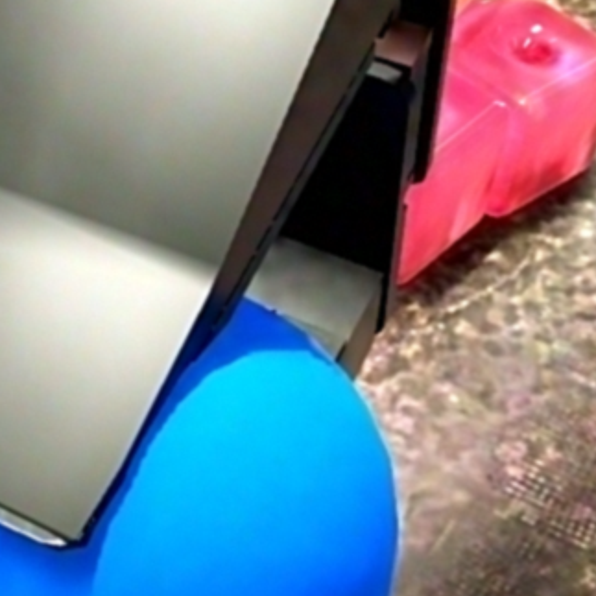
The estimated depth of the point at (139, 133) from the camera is 115 millimetres.
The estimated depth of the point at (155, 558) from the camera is 103 millimetres.
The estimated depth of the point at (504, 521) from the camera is 360 millimetres.
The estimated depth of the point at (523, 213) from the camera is 456 millimetres.
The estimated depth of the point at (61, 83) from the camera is 118 millimetres.
